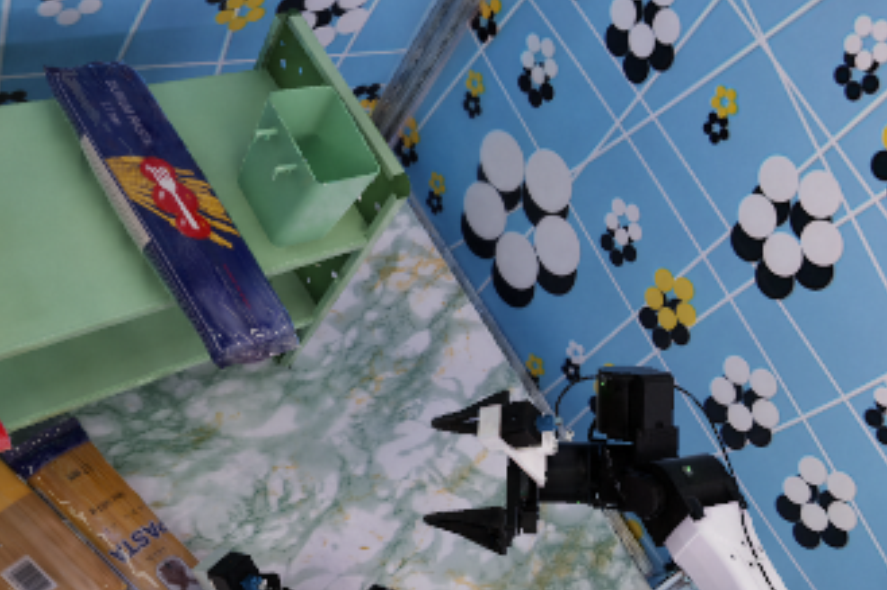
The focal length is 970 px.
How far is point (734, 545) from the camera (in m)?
0.790
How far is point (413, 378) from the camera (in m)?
1.185
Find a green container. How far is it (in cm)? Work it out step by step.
Location: (311, 160)
Edges: (266, 102), (335, 223)
Size in the image = √((335 - 266)² + (223 - 102)²) = 139 px
True size ≈ 11.3 cm
Depth = focal length · true size / size in the image = 970 · 11.3 / 139 = 78.9 cm
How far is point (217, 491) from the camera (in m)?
0.995
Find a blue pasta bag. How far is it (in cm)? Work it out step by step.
Location: (238, 324)
Edges: (81, 64), (263, 360)
Size in the image = √((263 - 81)² + (360 - 64)²) = 347 px
True size ≈ 27.2 cm
Depth = focal length · true size / size in the image = 970 · 27.2 / 347 = 76.0 cm
